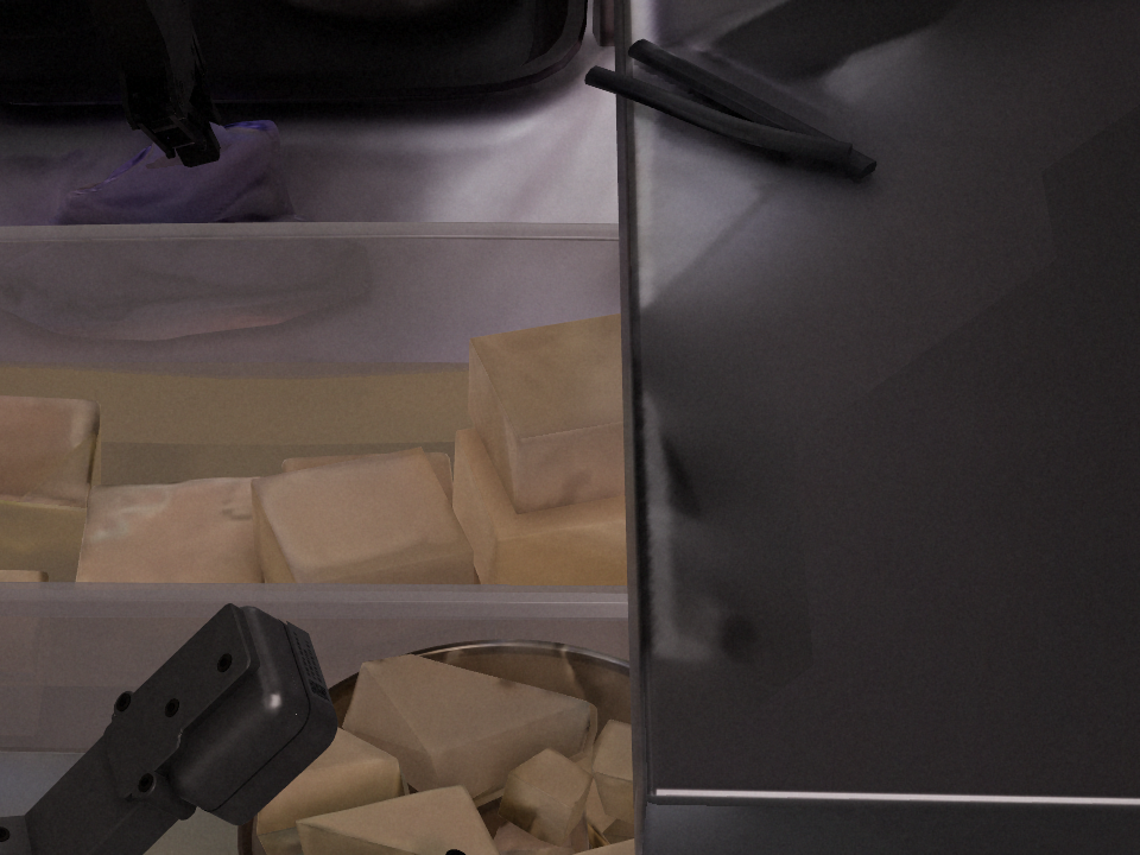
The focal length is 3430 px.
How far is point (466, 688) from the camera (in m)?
1.203
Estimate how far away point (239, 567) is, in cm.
142.4
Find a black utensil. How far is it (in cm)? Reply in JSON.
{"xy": [778, 134], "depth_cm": 92.8}
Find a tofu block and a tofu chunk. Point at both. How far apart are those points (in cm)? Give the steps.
Tofu block: at (7, 449), depth ≈ 148.4 cm
Tofu chunk: at (551, 784), depth ≈ 117.0 cm
Difference in the image plane ≈ 24.6 cm
Depth difference = 148.4 - 117.0 = 31.4 cm
Distance = sqrt(difference in the image plane^2 + depth difference^2) = sqrt(24.6^2 + 31.4^2) = 39.9 cm
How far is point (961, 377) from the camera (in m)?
0.860
